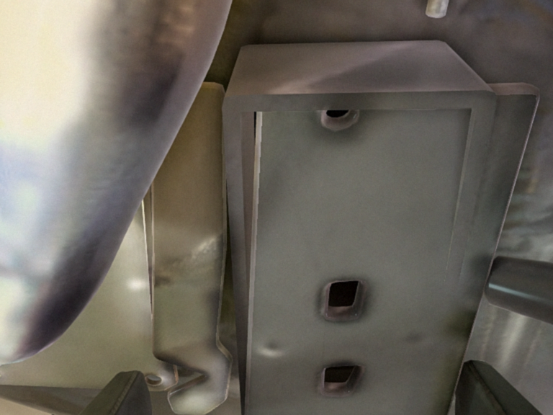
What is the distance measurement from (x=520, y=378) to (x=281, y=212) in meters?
0.092

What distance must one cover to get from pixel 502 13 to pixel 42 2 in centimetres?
6.4

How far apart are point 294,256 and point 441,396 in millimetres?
42

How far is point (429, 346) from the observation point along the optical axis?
7.7 cm

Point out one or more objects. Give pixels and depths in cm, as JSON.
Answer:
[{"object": "grey cover", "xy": [415, 104], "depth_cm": 5.4}]

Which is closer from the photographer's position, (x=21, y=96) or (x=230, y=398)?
(x=21, y=96)

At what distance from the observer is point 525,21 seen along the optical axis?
0.229 ft

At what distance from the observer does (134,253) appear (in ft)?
0.306

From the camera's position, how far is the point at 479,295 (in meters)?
0.071

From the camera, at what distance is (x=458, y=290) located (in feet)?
0.233

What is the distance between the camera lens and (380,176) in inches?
2.39

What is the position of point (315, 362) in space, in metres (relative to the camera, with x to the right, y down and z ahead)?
(0.006, 0.026, 0.078)

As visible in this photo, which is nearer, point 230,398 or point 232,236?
point 232,236

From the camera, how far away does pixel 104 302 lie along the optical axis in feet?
0.331

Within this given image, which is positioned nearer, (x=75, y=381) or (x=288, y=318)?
(x=288, y=318)

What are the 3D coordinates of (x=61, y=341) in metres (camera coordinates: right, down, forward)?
(-0.050, 0.031, 0.108)

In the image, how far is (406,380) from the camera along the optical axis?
81mm

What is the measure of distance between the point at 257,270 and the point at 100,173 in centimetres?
3.2
